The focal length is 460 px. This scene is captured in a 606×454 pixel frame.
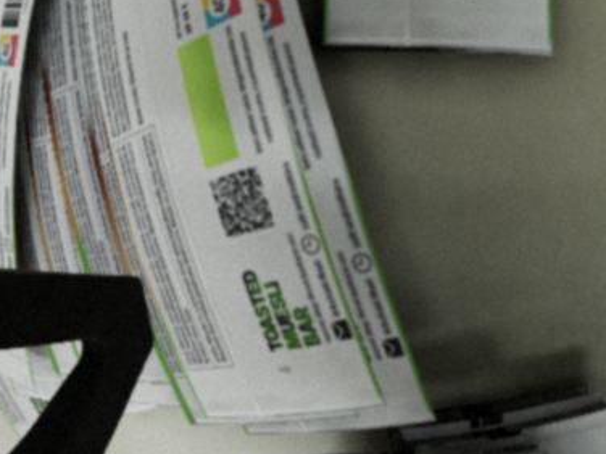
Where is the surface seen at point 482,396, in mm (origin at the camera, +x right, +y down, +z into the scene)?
(70, 73, 172)

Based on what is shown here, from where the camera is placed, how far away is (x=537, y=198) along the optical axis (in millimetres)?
149

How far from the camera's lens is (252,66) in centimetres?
13.7

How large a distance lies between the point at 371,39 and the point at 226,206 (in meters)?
0.073

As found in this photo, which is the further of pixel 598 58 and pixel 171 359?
pixel 171 359

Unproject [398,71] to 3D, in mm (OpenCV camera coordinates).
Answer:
(33, -54, 151)

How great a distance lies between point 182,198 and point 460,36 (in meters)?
0.109

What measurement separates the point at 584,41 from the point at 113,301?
0.539 ft

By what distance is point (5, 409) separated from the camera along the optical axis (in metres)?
0.252

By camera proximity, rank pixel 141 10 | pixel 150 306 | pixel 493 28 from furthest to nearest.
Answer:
pixel 150 306 > pixel 141 10 > pixel 493 28

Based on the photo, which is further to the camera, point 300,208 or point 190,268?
point 190,268

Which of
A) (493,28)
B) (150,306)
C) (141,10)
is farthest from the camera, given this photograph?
(150,306)

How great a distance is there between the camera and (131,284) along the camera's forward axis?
80 millimetres

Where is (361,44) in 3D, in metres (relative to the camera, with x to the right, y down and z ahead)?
(0.018, -0.060, 0.141)

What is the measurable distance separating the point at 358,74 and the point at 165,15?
7.4cm

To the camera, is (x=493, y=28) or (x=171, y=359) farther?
(x=171, y=359)

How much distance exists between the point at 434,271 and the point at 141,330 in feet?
0.372

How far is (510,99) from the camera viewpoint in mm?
144

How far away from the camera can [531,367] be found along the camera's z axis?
0.538 ft

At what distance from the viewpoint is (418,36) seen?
0.136 m

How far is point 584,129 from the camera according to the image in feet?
0.456

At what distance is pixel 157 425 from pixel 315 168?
16.6 centimetres

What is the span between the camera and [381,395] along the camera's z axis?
14.4 cm
